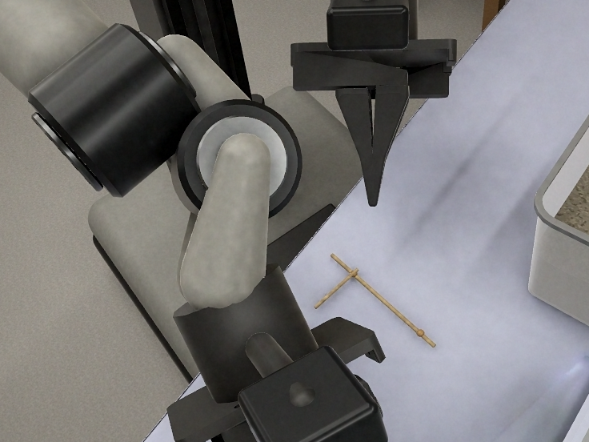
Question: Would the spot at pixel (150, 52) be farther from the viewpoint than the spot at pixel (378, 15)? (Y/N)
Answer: N

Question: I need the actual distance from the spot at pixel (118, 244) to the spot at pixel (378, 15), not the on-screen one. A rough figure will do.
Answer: The straight-line distance between the spot at pixel (118, 244) and the spot at pixel (378, 15) is 91 cm.

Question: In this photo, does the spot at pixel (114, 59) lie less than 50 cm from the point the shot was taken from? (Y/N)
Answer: Y

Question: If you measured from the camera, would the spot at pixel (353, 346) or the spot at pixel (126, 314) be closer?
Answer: Of the two, the spot at pixel (353, 346) and the spot at pixel (126, 314), the one nearest the camera is the spot at pixel (353, 346).

